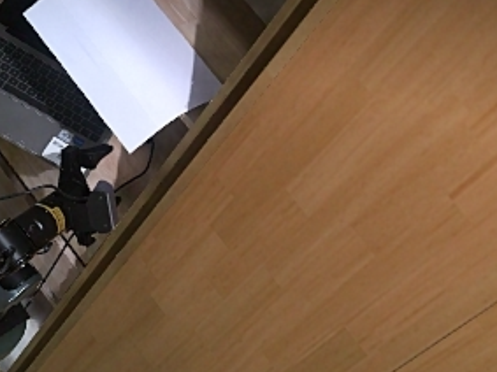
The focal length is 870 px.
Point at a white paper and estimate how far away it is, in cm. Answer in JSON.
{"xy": [99, 23], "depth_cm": 139.7}
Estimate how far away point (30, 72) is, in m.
1.679
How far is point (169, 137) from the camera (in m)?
1.785
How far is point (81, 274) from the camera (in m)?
1.694
